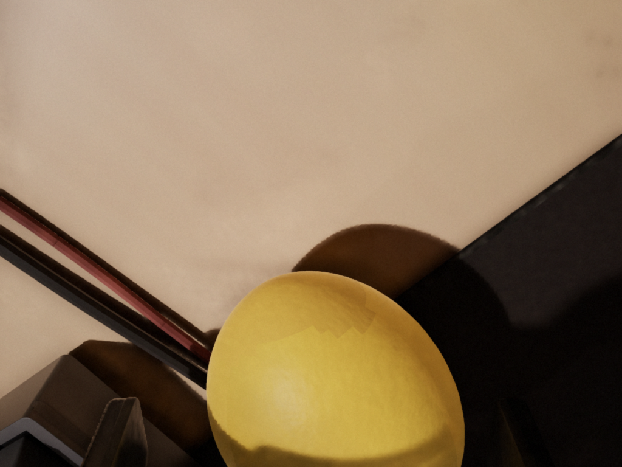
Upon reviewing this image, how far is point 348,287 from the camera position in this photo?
125 millimetres

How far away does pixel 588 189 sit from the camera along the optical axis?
0.14 meters

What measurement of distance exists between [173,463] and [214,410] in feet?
0.17

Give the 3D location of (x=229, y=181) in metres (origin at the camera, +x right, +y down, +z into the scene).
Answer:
(-0.020, -0.013, 0.146)

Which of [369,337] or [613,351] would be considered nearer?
[369,337]

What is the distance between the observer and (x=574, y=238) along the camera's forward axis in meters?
0.15

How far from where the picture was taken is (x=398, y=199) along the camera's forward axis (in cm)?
14.7

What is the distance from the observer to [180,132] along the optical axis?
140 millimetres

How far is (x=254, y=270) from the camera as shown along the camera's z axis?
15.7 cm

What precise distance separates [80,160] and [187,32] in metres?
0.04

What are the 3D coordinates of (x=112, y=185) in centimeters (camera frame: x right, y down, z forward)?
(-4.9, -1.2, 14.6)

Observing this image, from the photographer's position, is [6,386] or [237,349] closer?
[237,349]

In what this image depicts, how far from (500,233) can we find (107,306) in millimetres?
107

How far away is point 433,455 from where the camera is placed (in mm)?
123

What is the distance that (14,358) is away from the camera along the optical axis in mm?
171

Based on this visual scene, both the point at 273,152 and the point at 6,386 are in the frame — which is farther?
the point at 6,386
